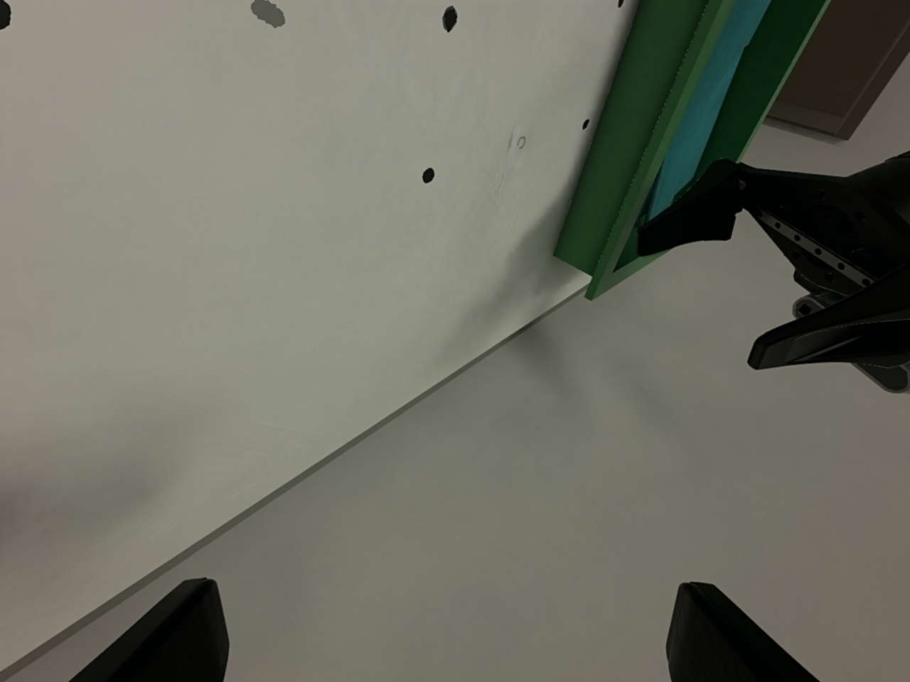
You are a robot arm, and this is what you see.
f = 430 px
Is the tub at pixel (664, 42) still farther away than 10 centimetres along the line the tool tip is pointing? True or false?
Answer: True.
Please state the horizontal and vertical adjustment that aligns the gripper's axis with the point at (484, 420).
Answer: 2.8 centimetres to the right, then 10.6 centimetres down.
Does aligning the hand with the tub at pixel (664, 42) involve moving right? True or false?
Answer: True.
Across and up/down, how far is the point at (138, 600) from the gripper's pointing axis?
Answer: 18.2 centimetres to the left, then 14.3 centimetres down.
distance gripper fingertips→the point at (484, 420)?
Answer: Approx. 29.6 centimetres.
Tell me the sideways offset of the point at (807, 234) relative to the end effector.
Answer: 20.7 centimetres to the right.
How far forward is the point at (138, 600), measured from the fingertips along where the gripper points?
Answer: Approx. 12.7 centimetres.
